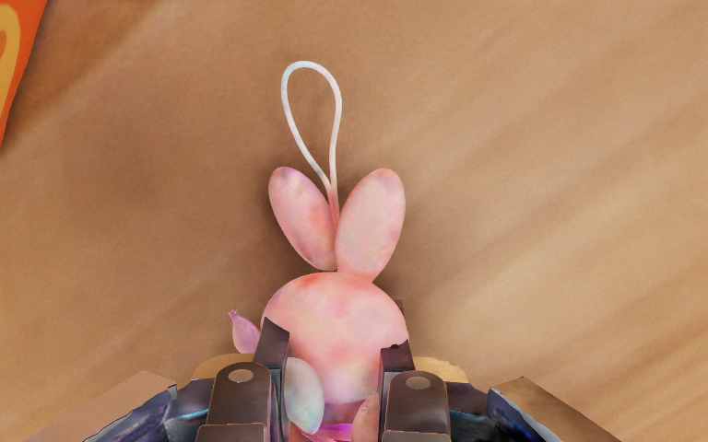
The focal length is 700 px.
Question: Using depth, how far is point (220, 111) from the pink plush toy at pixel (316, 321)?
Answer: 2.2 inches

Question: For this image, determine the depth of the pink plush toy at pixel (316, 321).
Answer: 6.1 inches

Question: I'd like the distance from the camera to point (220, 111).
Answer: 6.7 inches

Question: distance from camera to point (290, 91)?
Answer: 6.6 inches

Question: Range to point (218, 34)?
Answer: 6.5 inches

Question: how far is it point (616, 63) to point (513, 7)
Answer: 1.1 inches

